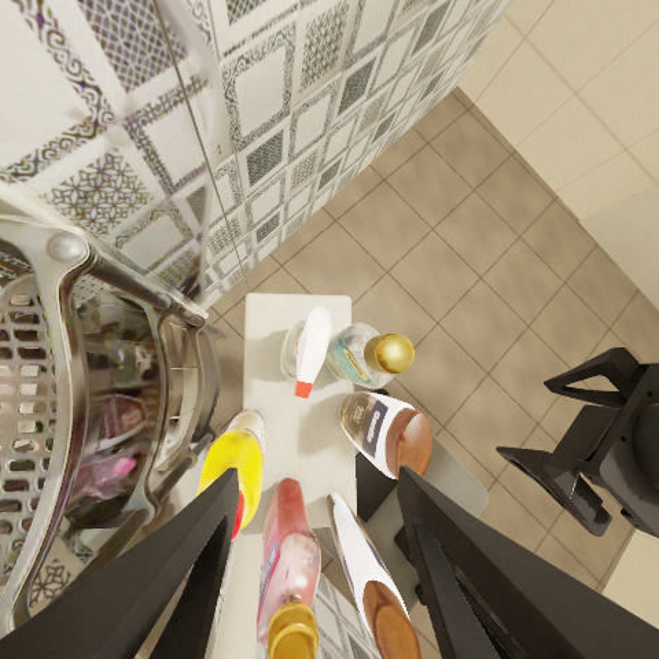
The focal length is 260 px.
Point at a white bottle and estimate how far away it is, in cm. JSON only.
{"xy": [378, 604], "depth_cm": 23.7}
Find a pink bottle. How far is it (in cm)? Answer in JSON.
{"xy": [295, 551], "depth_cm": 26.5}
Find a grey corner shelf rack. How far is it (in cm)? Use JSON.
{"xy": [61, 326], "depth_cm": 22.1}
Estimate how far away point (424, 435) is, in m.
0.259
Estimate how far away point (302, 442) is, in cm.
45.0
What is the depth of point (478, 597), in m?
0.518
